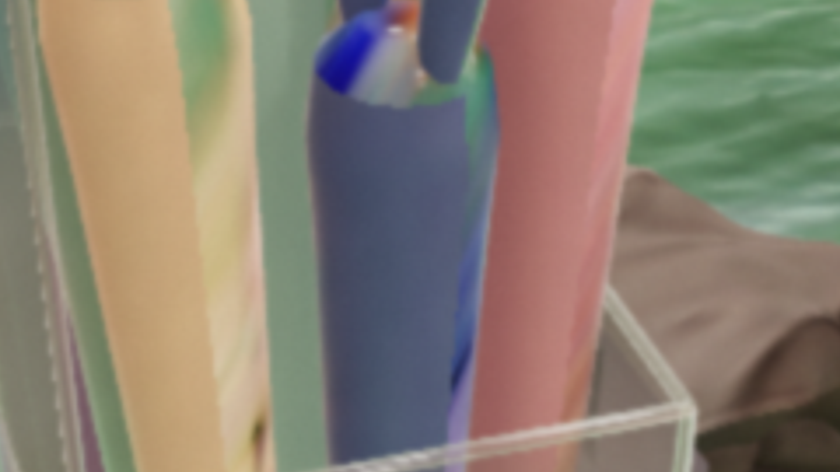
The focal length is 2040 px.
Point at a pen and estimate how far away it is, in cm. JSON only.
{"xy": [159, 183], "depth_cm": 13.1}
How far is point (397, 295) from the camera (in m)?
0.142
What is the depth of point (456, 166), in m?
0.136
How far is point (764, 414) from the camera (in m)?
0.264
